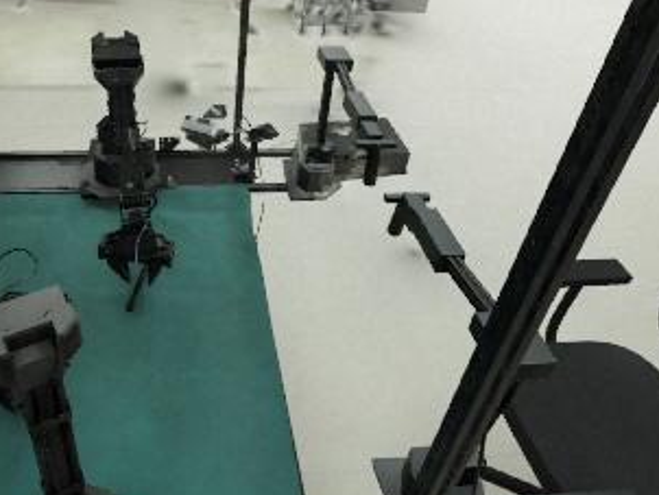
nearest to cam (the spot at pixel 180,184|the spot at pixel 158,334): The spot at pixel 158,334.
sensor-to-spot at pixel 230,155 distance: 1651 mm.
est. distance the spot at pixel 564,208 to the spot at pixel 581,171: 23 mm.
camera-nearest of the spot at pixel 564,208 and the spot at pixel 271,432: The spot at pixel 564,208.
